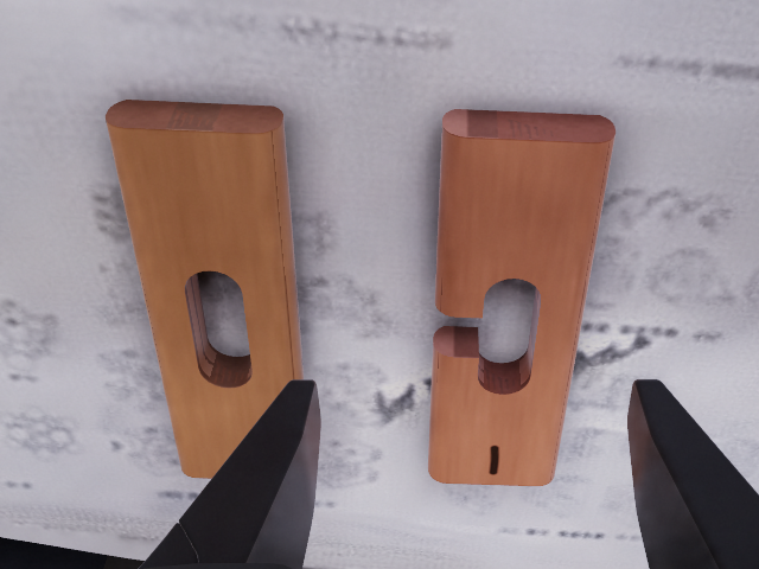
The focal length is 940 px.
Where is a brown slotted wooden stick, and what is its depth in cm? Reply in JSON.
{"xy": [202, 167], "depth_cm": 15.6}
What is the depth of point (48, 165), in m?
0.167
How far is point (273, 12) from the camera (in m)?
0.148
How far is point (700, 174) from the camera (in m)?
0.168
